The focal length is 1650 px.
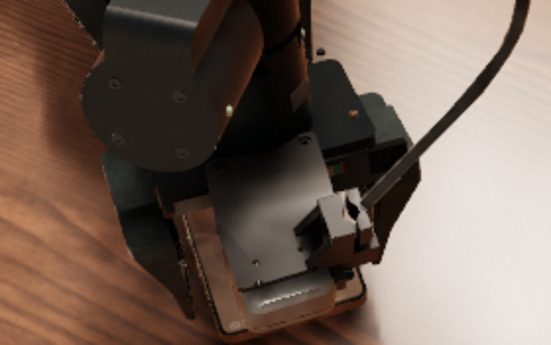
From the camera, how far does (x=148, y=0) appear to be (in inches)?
24.33

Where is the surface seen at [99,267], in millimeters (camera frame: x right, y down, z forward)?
(-92, 49, 853)

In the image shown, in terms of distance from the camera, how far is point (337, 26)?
3.052 ft

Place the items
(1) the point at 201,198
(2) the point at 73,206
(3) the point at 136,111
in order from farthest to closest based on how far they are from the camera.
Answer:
(2) the point at 73,206 → (1) the point at 201,198 → (3) the point at 136,111

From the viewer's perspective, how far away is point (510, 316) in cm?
82.5

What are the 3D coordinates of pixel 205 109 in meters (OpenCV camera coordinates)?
(-0.027, -0.024, 0.625)

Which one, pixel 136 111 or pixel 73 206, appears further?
pixel 73 206

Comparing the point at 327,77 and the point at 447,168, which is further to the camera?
the point at 447,168

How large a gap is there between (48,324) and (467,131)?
246 millimetres

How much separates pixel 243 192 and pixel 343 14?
24.7 centimetres

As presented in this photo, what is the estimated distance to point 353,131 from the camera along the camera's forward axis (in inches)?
29.25

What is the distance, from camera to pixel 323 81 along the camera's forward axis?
2.540 ft

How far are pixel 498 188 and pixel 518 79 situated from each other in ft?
0.234

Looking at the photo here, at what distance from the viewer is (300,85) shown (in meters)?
0.727

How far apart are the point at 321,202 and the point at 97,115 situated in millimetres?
103

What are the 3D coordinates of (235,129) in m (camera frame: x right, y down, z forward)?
(-0.018, -0.019, 0.724)

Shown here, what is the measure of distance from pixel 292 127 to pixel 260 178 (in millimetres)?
30

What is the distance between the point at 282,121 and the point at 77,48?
24.0 cm

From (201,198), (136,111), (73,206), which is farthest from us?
(73,206)

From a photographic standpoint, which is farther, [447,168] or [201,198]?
[447,168]

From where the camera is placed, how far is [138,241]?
744 mm

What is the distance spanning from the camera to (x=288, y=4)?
70.0 centimetres

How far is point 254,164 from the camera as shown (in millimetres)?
727
